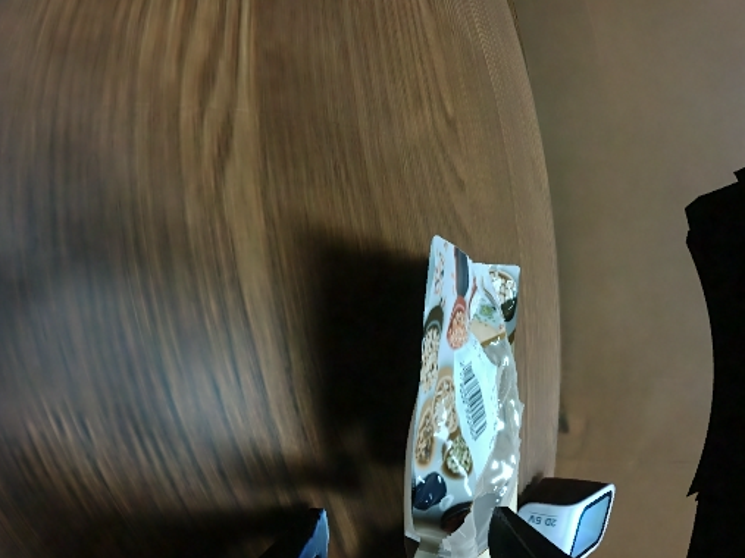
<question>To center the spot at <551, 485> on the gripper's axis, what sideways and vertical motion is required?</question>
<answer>right 6.3in, then down 7.1in</answer>
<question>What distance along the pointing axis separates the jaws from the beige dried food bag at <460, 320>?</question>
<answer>roughly 0.8in</answer>
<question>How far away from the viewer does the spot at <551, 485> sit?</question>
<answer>roughly 12.1in</answer>
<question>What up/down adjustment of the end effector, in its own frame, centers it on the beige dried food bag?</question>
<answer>up 2.4in</answer>
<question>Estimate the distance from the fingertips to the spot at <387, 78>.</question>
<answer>roughly 6.3in</answer>
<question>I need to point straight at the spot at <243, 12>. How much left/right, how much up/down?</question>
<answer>left 1.9in, then up 5.9in</answer>
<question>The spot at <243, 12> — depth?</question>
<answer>roughly 2.7in</answer>
